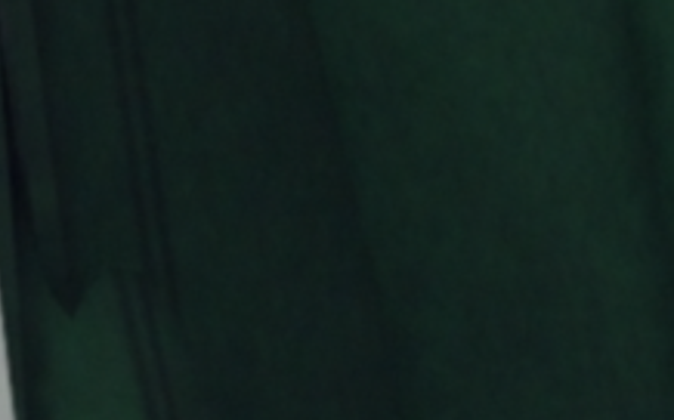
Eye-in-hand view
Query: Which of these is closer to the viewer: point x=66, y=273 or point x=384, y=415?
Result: point x=66, y=273
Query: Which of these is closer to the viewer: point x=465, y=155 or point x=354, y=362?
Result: point x=354, y=362
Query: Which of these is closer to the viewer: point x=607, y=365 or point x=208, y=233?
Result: point x=208, y=233
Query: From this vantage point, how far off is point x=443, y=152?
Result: 209 millimeters
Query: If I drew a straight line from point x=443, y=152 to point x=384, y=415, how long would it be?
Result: 41 millimeters
